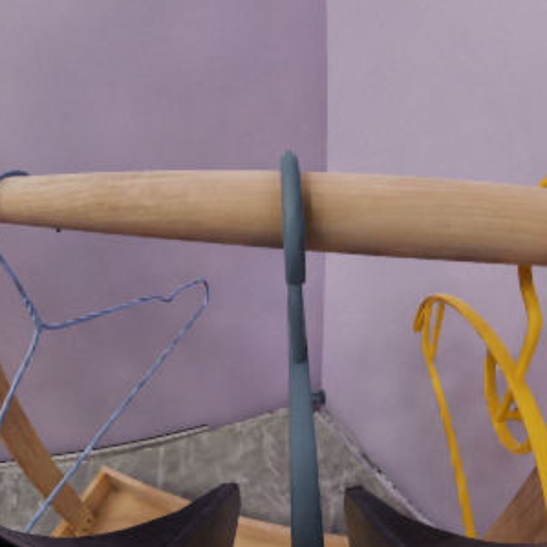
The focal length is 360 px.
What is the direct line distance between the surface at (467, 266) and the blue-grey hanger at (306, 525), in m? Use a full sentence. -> The real-world distance between the surface at (467, 266) and the blue-grey hanger at (306, 525) is approximately 0.337 m.
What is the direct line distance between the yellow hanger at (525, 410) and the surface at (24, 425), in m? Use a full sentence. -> The real-world distance between the yellow hanger at (525, 410) and the surface at (24, 425) is approximately 0.502 m.
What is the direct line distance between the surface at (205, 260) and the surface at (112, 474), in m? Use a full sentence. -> The real-world distance between the surface at (205, 260) and the surface at (112, 474) is approximately 0.420 m.
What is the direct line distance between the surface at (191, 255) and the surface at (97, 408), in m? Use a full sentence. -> The real-world distance between the surface at (191, 255) and the surface at (97, 408) is approximately 0.351 m.
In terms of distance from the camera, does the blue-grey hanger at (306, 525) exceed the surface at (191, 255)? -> No.
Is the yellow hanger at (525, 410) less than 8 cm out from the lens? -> No.
